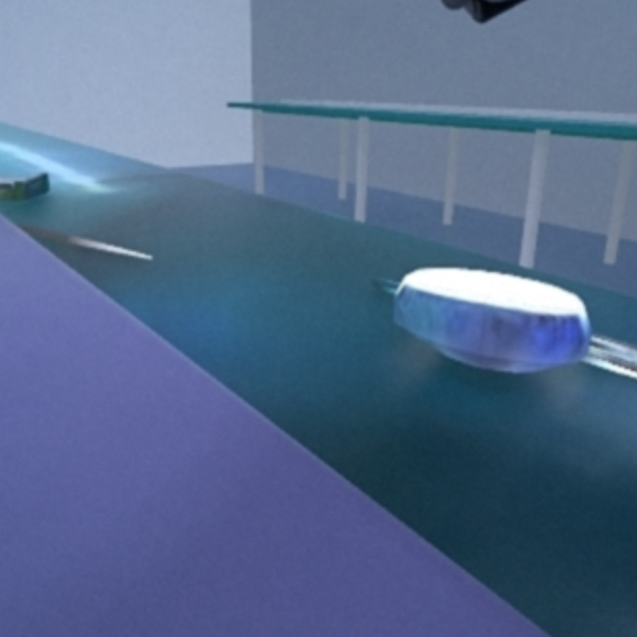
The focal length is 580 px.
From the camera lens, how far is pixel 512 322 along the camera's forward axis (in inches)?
6.29

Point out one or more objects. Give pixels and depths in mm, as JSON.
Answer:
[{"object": "silver tweezers", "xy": [613, 357], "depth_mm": 171}, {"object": "round puck", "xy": [537, 328], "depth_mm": 159}]

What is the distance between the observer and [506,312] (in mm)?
160

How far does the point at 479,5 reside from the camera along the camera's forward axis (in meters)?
0.581

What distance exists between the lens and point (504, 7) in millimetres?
589

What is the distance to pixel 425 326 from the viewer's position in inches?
6.88

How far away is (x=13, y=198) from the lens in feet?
1.340

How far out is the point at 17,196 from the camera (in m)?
0.407
